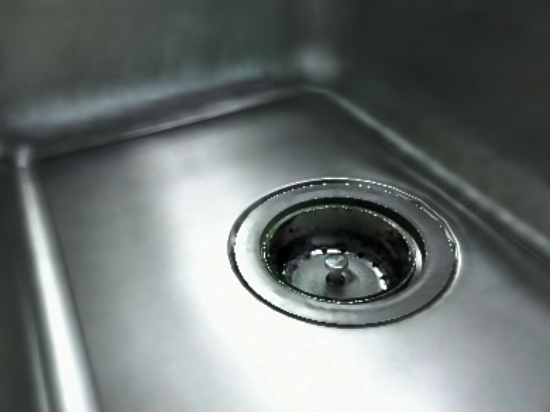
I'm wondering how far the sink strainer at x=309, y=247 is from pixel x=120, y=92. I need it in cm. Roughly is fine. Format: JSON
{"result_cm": 18}
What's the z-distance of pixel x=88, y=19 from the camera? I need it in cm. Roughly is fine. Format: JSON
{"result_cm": 35}
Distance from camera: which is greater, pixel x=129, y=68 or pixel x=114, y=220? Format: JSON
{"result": "pixel x=129, y=68"}
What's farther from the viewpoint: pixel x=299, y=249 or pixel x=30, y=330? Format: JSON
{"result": "pixel x=299, y=249"}
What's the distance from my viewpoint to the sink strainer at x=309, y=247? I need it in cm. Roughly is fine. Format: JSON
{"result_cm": 32}
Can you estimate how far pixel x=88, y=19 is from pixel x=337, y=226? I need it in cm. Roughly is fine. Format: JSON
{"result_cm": 21}
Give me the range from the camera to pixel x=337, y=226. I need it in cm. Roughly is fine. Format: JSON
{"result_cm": 32}
